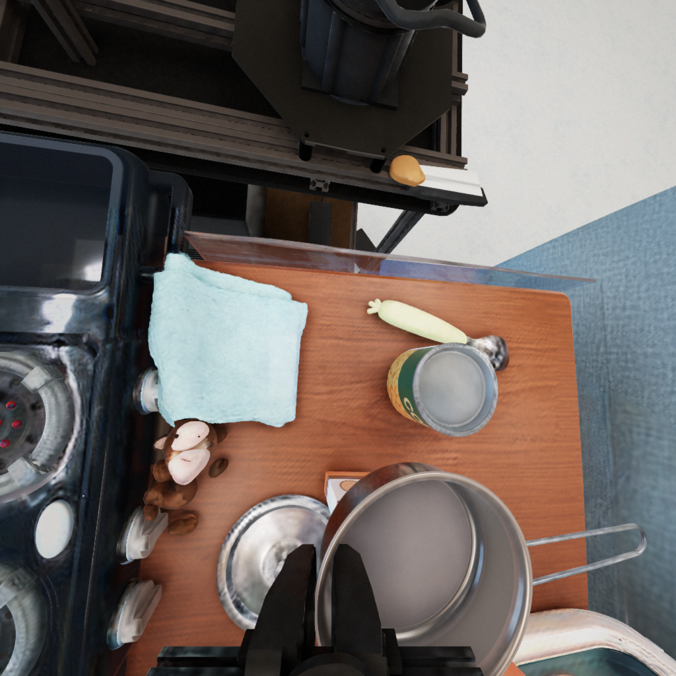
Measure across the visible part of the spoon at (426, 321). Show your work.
Physical span ≈ 13.8 cm
Opposite edges: (375, 299), (509, 358)
Span in the image = √((509 - 375)² + (358 - 299)²) = 146 px
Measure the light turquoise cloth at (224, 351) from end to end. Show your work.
Physical span ≈ 11.4 cm
Opposite edges: (218, 423), (232, 275)
Span in the image = √((232 - 218)² + (423 - 275)²) = 149 px
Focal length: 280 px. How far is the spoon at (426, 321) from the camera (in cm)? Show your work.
Distance from the camera = focal length · physical span / span in the image = 280 · 13.8 / 146 = 26.5 cm
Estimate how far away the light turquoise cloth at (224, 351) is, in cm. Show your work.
Distance from the camera = focal length · physical span / span in the image = 280 · 11.4 / 149 = 21.4 cm
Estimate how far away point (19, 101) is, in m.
0.228
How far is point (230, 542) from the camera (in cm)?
20.9
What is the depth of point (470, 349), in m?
0.205
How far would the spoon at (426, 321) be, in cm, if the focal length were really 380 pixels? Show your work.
Distance from the camera = focal length · physical span / span in the image = 380 · 13.8 / 146 = 35.9 cm
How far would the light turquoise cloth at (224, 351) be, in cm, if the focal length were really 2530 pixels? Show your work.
Distance from the camera = focal length · physical span / span in the image = 2530 · 11.4 / 149 = 193.6 cm
